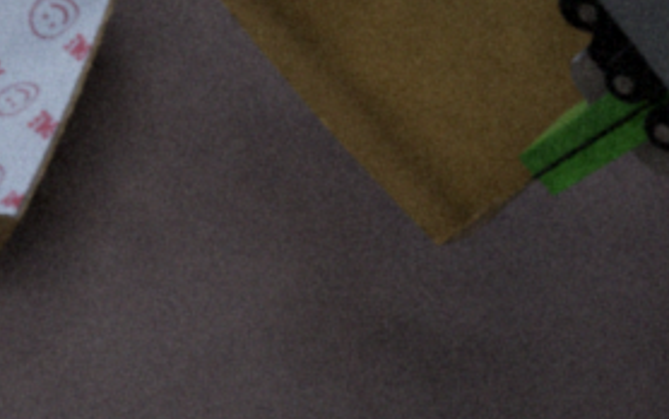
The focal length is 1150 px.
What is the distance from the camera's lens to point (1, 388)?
363 mm

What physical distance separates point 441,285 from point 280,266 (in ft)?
0.21

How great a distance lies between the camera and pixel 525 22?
0.36 metres

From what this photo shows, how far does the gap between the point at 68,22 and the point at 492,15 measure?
0.582ft

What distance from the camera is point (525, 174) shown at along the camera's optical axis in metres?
0.35

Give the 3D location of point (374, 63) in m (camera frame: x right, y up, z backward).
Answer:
(0.013, 0.047, -0.375)

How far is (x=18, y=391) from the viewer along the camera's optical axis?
0.36 meters

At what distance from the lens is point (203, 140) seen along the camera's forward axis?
456mm

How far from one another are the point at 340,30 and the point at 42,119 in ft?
0.37

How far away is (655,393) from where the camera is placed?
43.7 cm

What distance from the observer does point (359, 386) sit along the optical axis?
1.319 ft

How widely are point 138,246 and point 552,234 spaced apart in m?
0.17

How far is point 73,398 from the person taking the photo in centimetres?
36.8

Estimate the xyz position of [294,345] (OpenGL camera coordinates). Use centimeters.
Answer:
(-1.4, -4.8, -40.5)

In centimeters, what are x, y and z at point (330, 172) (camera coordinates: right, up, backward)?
(-0.2, 1.5, -46.4)

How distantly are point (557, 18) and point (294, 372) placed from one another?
0.481 feet

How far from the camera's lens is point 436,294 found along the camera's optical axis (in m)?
0.44
